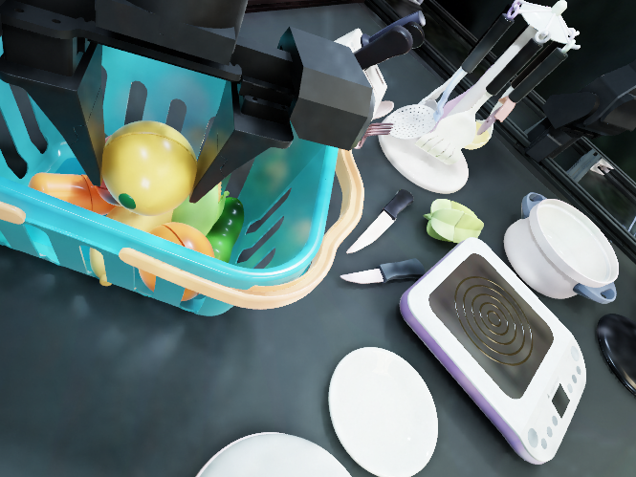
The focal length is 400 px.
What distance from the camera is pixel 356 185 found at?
27.9 centimetres

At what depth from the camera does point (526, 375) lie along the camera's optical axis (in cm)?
38.6

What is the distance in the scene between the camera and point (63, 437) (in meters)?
0.231

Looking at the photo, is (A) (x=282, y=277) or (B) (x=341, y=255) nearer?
(A) (x=282, y=277)

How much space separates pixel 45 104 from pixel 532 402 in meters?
0.415

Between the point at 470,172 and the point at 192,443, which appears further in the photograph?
the point at 470,172

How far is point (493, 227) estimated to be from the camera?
1.804 feet

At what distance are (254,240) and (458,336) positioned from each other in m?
0.200

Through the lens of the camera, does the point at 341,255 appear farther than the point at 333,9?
No

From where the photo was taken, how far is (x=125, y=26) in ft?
0.447

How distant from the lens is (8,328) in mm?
246

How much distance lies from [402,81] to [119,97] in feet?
1.554

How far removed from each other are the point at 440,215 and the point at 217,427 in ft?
1.035

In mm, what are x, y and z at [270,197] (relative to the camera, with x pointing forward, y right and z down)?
(350, -43, -36)

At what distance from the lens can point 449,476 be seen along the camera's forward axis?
1.102 ft

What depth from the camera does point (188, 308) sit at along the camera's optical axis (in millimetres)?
303

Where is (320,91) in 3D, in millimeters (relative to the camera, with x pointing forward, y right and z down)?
(172, 0, -62)
